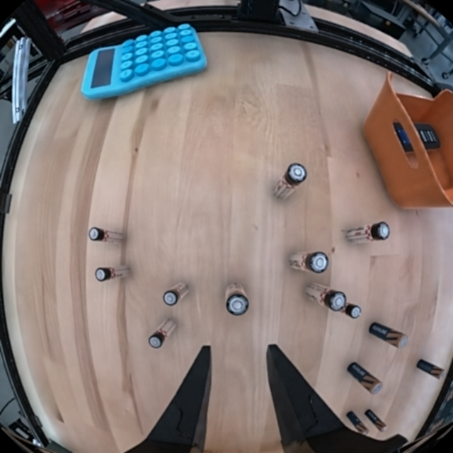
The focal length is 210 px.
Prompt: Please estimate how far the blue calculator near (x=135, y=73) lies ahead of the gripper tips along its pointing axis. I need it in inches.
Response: 7.1 inches

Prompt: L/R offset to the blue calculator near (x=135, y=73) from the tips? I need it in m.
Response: left by 0.115 meters

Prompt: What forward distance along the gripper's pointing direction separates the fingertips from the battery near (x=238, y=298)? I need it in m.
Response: 0.034 meters

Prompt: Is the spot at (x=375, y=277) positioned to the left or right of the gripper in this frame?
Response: right

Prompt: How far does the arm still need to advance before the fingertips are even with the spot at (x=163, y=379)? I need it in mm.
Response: 25 millimeters

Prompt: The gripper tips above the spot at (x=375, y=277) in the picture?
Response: no

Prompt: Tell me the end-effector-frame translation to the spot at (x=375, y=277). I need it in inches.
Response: right by 5.7 inches; down by 0.8 inches; forward by 2.9 inches

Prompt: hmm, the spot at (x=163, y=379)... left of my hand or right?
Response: left

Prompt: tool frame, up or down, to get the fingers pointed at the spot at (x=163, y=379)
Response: down

